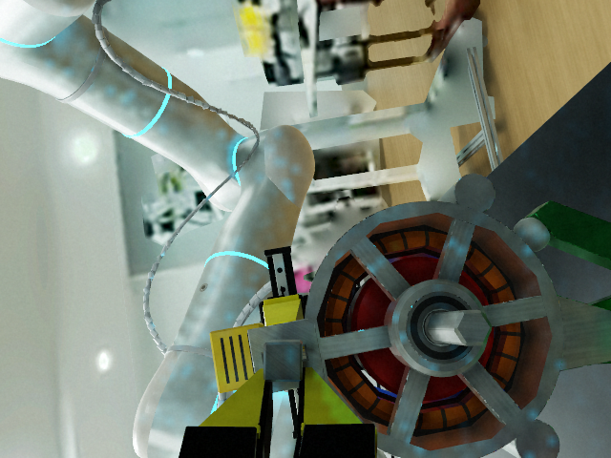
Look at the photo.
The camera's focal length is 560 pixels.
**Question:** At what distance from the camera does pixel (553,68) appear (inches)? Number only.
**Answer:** 71.8

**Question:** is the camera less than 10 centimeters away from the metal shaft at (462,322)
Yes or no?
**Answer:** no

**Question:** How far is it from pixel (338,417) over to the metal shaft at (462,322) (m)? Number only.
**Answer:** 0.043

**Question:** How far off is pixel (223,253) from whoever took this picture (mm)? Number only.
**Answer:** 687

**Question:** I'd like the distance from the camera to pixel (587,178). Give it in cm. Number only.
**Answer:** 39.3

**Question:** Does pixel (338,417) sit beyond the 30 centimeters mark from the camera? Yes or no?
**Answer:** no

